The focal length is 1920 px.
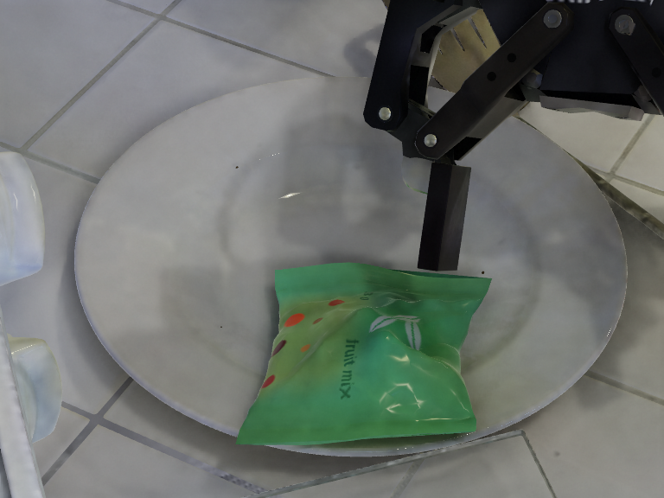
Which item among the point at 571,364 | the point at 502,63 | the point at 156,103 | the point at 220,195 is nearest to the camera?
the point at 502,63

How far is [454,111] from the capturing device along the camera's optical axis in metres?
0.641

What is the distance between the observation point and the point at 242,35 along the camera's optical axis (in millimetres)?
876

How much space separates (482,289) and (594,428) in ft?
0.219

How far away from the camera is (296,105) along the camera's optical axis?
803 millimetres

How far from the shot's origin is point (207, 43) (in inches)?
34.25

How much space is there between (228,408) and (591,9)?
18.7cm

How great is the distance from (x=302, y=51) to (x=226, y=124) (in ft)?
0.291

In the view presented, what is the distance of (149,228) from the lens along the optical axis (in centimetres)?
74.9

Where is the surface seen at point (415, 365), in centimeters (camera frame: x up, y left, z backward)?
(-4.0, -2.9, -66.5)

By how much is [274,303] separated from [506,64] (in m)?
0.157

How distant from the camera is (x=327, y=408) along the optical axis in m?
0.663

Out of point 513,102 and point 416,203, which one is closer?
point 513,102

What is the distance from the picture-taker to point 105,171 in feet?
2.634

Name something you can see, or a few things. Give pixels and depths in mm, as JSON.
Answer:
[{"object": "green packet", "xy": [347, 321], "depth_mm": 680}]

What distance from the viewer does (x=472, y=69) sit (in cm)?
83.7

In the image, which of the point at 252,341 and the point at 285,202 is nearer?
the point at 252,341

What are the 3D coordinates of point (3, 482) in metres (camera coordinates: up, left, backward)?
(-0.051, 0.071, -0.416)
